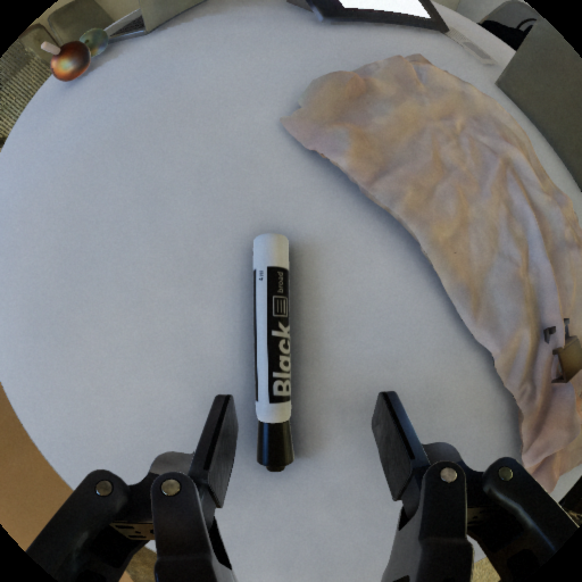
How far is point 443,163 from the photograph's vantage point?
16.0 cm

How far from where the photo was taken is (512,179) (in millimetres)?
156

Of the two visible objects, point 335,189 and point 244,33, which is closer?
point 335,189

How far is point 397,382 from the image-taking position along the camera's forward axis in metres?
0.13

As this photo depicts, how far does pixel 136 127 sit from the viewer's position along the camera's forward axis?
165mm

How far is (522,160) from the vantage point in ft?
0.51

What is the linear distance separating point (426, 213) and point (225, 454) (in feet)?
0.52

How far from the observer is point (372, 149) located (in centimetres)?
14.9

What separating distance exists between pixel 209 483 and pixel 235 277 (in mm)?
104

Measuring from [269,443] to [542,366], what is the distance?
0.19m

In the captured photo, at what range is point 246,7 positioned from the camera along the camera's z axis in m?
0.24

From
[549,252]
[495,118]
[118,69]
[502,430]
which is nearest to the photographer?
[502,430]

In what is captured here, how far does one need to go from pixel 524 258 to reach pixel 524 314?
0.165ft

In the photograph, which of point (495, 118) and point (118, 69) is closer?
point (495, 118)

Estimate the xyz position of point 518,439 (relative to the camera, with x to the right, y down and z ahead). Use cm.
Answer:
(17.6, 11.5, 11.8)

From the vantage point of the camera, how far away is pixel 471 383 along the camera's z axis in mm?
128

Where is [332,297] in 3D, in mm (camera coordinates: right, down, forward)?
(22, 3, 138)
